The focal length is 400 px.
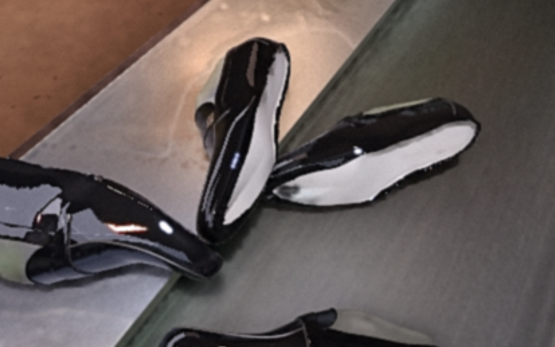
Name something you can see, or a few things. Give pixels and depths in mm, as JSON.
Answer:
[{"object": "black shoe", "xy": [311, 175], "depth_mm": 449}]

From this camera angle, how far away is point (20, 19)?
1.63m

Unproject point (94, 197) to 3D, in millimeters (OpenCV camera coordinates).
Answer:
(-152, 20, 376)

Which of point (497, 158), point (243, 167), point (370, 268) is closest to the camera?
point (243, 167)

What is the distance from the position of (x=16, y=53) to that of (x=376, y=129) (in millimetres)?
1527

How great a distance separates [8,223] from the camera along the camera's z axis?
39.3 centimetres

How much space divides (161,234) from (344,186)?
0.20m

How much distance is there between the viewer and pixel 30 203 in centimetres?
39.2

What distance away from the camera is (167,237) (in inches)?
14.42

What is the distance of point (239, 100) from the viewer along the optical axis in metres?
0.42

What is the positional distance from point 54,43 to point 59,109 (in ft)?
0.97

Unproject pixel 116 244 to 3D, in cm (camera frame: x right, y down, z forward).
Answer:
(-13.2, 5.9, 36.8)

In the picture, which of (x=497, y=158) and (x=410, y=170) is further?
(x=497, y=158)

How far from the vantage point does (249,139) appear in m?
0.40

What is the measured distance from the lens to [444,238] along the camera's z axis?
47.7 cm

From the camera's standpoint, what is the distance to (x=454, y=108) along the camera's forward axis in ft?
1.49

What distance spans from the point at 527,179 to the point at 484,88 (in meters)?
0.16
